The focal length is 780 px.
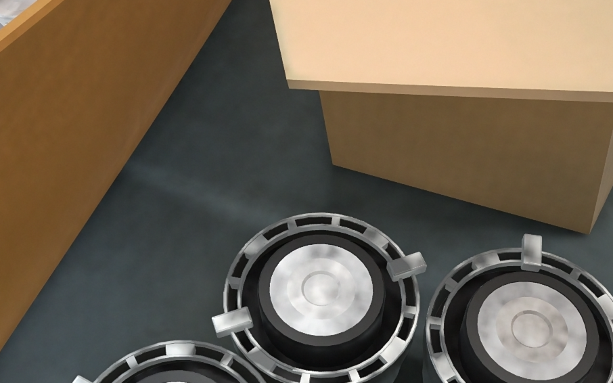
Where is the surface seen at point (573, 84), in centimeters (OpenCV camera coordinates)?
(5.5, -2.2, 15.9)

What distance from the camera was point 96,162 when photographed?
32.5cm

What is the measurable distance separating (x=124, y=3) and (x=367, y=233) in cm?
11.3

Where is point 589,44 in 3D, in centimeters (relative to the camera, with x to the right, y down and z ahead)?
(6.0, -3.1, 16.5)

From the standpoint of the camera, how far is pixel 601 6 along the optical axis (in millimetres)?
172

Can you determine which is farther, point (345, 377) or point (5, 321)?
point (5, 321)

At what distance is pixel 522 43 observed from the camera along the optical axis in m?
0.170

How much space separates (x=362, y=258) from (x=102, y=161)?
0.136 m

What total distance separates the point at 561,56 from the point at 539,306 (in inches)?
4.01

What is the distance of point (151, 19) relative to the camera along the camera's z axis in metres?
0.298

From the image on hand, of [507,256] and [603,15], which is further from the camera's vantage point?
[507,256]

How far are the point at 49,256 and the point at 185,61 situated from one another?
0.120 m

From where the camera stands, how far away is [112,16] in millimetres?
263

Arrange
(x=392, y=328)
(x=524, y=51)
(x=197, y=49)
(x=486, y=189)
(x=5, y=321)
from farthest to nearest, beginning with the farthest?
(x=197, y=49)
(x=486, y=189)
(x=5, y=321)
(x=392, y=328)
(x=524, y=51)

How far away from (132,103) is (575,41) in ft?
0.692

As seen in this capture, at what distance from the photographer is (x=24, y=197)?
0.277 meters

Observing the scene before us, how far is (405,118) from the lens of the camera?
0.319 m

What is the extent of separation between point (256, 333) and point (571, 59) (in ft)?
0.457

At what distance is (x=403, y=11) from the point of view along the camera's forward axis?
185 millimetres

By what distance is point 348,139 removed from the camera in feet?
1.132

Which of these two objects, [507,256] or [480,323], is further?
[507,256]

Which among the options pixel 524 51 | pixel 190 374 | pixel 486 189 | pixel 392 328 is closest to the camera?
pixel 524 51

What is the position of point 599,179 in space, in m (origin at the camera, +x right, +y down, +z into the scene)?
(0.117, -0.005, 0.309)
